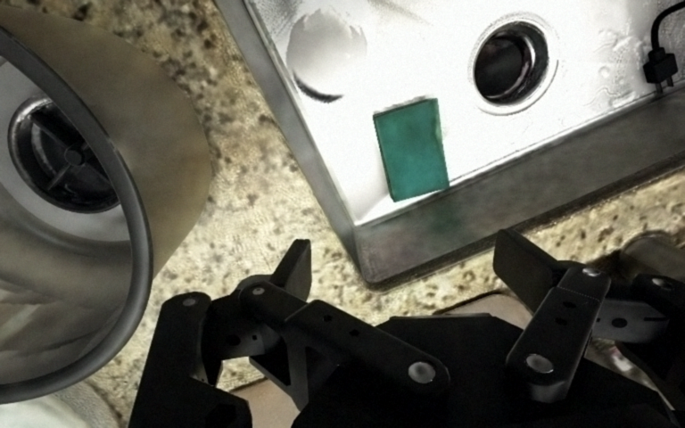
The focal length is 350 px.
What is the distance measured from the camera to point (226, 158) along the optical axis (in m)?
0.272

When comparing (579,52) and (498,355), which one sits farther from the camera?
(579,52)

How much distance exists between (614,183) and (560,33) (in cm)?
19.7

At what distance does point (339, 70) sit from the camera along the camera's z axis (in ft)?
1.293

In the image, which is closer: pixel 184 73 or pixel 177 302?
pixel 177 302

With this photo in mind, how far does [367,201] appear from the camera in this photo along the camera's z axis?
0.459 meters

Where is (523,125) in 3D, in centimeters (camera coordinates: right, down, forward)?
(22.8, -11.2, 43.6)

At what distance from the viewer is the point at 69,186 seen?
25.8 cm

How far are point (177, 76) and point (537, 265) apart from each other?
253 mm

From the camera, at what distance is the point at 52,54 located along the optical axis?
0.466ft

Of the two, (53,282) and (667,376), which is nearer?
(667,376)

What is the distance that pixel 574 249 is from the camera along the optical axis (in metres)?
0.332

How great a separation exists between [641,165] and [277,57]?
38.4 cm

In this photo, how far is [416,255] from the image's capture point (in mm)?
369

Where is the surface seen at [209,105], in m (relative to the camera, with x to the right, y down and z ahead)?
(-0.099, -0.080, 0.256)

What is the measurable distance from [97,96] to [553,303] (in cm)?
18.7

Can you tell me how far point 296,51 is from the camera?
38.2 cm
